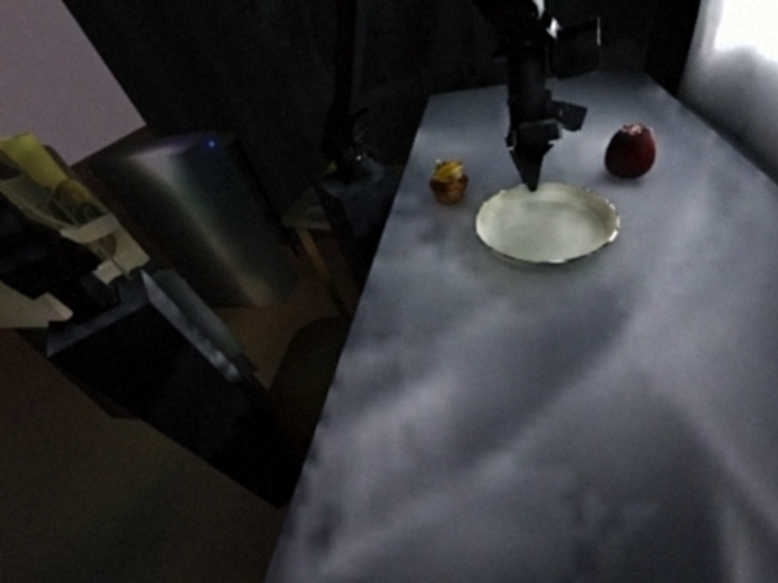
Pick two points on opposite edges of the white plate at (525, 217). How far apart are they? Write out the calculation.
Actual span ≈ 19.6 cm
Opposite edges: (475, 225), (619, 225)
Span in pixels = 619 - 475 = 144 px
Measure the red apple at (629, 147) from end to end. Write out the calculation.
Actual span ≈ 8.3 cm
Opposite edges: (629, 126), (629, 180)
Span in pixels = 180 - 126 = 54 px
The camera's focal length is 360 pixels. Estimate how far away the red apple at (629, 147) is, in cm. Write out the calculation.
Distance = focal length · actual span / span in pixels = 360 · 8.3 / 54 = 55.3 cm
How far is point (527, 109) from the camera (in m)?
0.533
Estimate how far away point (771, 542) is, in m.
0.248
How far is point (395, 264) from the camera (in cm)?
53.9
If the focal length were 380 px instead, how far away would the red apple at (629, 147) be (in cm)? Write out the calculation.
Distance = focal length · actual span / span in pixels = 380 · 8.3 / 54 = 58.4 cm
